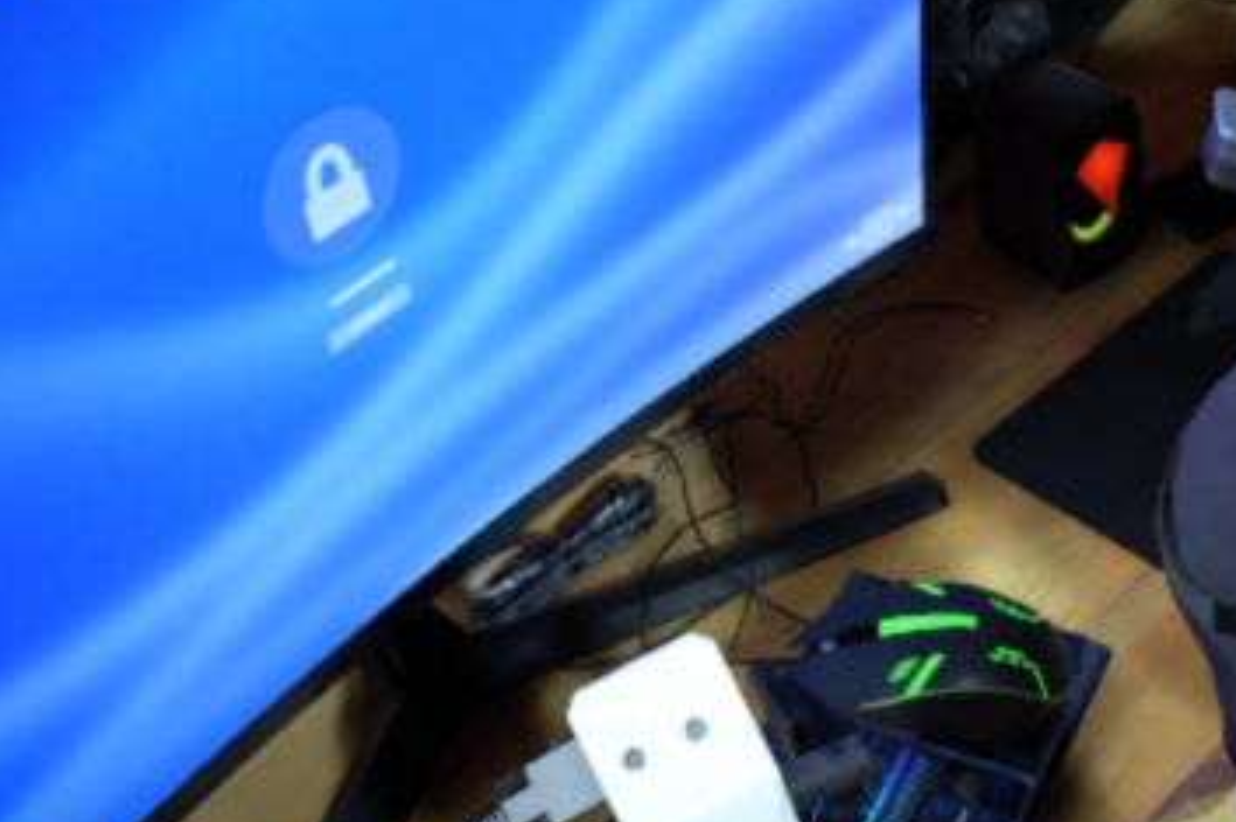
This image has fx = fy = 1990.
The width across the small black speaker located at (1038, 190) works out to 0.093 m.
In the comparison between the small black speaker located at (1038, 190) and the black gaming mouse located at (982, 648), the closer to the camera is the black gaming mouse.
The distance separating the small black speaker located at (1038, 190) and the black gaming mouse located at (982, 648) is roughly 0.320 m.
